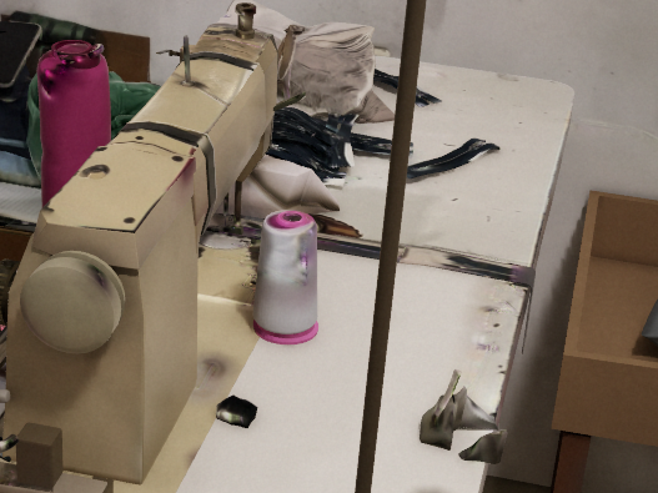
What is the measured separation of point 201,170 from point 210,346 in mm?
202

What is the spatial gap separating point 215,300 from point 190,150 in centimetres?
24.8

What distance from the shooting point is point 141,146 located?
1.234 m

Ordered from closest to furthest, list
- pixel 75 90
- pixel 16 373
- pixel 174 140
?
pixel 16 373, pixel 174 140, pixel 75 90

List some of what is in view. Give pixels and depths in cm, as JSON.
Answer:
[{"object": "beige sewing machine hand wheel", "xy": [58, 313], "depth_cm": 109.7}, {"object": "dark grey scraps", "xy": [435, 418], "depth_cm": 127.3}, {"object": "white thread cone", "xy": [275, 317], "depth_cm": 137.8}]

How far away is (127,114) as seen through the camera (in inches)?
81.01

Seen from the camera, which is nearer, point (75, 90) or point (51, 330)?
point (51, 330)

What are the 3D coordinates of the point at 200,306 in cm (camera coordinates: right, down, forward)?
(-12.4, 5.8, 144.2)

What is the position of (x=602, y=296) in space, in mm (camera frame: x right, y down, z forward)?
(386, 71, 2119)

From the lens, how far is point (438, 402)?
128.1 cm

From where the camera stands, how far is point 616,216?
2.184 metres

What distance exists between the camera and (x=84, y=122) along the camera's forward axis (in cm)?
137.8

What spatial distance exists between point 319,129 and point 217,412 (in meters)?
0.574

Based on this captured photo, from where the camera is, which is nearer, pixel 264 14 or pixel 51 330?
pixel 51 330

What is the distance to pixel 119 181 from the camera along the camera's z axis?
1.180 meters

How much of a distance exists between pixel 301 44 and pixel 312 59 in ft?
0.100

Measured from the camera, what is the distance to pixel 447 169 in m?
1.740

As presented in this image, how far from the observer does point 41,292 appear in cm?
109.1
